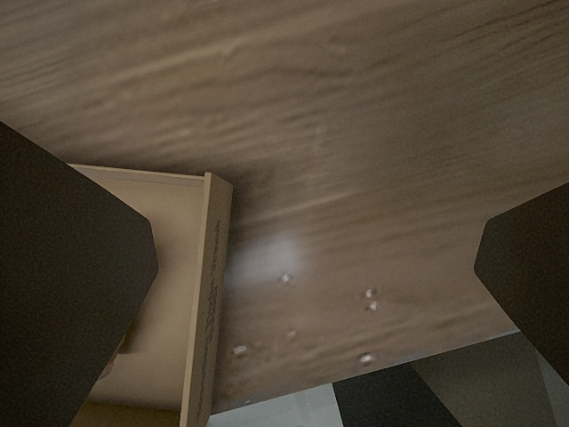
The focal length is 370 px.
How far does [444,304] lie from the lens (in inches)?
8.79

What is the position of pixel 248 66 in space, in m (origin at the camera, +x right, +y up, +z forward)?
(-0.022, 0.091, 0.227)

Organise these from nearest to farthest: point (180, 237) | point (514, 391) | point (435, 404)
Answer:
point (180, 237)
point (435, 404)
point (514, 391)

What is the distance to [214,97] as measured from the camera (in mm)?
226

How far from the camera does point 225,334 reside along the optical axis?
0.736ft

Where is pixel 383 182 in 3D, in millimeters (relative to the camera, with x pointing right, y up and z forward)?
(61, 19, 225)

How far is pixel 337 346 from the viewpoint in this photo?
0.734ft

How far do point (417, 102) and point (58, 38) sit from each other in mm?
226

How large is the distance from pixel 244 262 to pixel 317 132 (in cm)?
9.2

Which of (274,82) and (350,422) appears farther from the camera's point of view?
(350,422)

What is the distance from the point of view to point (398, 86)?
22.5 cm

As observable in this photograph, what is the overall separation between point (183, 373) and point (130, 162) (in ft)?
0.435

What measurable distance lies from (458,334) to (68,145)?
26.6 centimetres

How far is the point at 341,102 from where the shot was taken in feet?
0.740

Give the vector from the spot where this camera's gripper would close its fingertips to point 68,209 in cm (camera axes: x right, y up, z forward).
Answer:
(-3.2, 0.6, -2.7)

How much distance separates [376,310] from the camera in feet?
0.734

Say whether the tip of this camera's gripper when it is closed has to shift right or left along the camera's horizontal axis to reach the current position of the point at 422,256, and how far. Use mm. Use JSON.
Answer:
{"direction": "right", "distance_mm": 78}

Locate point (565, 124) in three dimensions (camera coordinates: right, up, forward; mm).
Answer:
(172, 54, 224)

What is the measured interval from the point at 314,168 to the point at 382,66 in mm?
76

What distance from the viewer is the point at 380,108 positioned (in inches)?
8.87

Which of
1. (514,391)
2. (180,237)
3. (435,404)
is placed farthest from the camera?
(514,391)

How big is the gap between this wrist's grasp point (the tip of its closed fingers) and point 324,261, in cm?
15.7

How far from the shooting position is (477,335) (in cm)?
22.3

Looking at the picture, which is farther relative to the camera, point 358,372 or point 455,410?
point 455,410

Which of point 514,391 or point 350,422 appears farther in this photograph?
point 514,391

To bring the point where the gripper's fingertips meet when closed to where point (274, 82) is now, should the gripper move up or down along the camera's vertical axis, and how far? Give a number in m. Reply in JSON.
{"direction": "up", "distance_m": 0.087}

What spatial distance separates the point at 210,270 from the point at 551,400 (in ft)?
4.258
